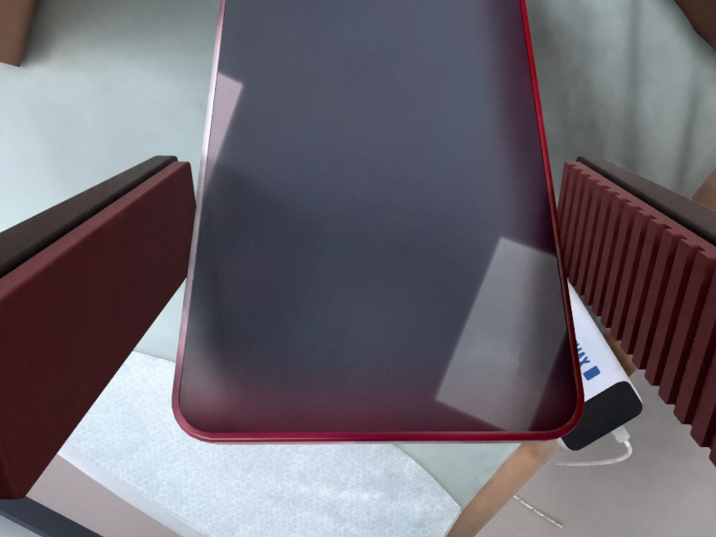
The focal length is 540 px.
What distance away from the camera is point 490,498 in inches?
17.16

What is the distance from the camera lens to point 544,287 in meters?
0.109

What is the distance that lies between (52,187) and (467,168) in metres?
0.368

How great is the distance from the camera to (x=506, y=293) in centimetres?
10.8

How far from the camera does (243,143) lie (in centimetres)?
12.2

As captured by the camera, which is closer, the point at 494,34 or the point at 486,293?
the point at 486,293

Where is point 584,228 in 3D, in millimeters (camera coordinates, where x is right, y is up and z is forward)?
(42, 7, 100)

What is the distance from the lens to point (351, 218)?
0.115 m

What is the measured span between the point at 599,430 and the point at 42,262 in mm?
407

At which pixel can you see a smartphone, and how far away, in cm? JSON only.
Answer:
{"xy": [317, 184], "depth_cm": 11.8}

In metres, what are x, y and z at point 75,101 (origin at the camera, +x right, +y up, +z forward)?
(-0.196, 0.116, 0.380)

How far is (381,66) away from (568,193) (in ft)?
0.178

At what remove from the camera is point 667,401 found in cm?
7.1

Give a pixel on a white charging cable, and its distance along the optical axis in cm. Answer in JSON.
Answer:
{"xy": [621, 430], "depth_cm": 40.1}

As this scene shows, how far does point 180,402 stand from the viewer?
10.1 cm

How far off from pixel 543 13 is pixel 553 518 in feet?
3.144

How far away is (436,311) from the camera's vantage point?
0.351 ft

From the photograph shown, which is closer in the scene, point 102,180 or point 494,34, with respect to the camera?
point 494,34

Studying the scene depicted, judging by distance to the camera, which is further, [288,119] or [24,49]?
[24,49]
